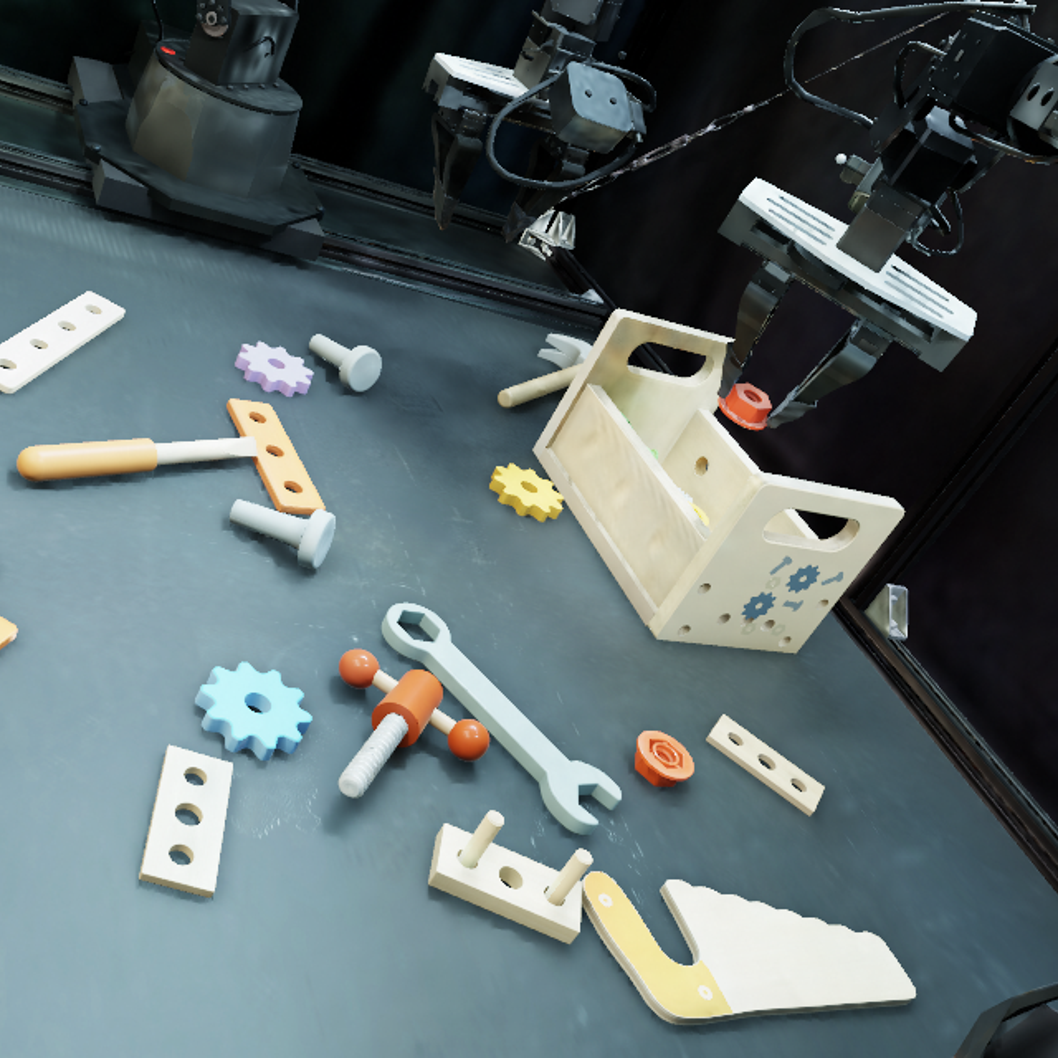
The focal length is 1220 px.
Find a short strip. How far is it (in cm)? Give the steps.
Location: (475, 876)
Edge pixels: (436, 837), (581, 899)
Size in the image = √((581 - 436)² + (899 - 837)²) = 158 px
Physical size ≈ 7.2 cm
Distance from the camera = focal length · physical size / size in the image = 1220 · 7.2 / 158 = 55.6 cm
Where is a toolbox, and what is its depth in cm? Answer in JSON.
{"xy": [743, 576], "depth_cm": 76.3}
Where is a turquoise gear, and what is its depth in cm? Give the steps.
Location: (225, 700)
Edge pixels: (204, 684), (302, 738)
Size in the image = √((302 - 204)² + (738 - 684)²) = 112 px
Physical size ≈ 5.2 cm
Distance from the camera = focal length · physical size / size in the image = 1220 · 5.2 / 112 = 56.6 cm
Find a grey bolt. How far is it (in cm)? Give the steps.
Location: (290, 531)
Edge pixels: (236, 499), (330, 546)
Size in the image = √((330 - 236)² + (546 - 499)²) = 105 px
Physical size ≈ 5.9 cm
Distance from the camera = focal length · physical size / size in the image = 1220 · 5.9 / 105 = 68.6 cm
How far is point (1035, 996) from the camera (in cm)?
30.3
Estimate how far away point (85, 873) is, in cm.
46.8
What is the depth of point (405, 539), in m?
0.751
